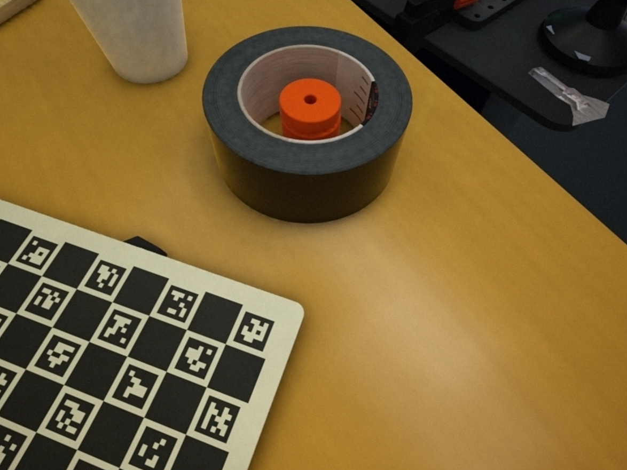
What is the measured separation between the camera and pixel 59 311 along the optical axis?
0.200 m

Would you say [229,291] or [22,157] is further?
[22,157]

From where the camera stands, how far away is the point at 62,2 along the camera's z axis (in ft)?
1.125

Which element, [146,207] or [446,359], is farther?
[146,207]

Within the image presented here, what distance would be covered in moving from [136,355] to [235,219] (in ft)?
0.300

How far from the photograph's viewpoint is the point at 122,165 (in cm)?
26.3

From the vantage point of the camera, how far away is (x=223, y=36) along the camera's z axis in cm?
32.9

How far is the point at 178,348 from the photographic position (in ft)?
0.633

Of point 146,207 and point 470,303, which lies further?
point 146,207

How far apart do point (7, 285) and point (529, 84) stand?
47.0cm

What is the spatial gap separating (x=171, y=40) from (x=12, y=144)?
0.405 ft

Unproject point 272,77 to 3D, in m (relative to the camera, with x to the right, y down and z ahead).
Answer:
(-0.026, -0.099, 0.260)

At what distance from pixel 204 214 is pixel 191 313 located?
6.9 cm

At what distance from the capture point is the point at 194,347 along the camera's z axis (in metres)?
0.193

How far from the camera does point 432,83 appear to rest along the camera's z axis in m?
0.309

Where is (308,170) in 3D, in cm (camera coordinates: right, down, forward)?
(-0.2, -3.1, 20.3)

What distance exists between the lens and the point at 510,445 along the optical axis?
19.2 cm

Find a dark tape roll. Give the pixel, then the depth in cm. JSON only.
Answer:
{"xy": [278, 161], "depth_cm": 20.5}
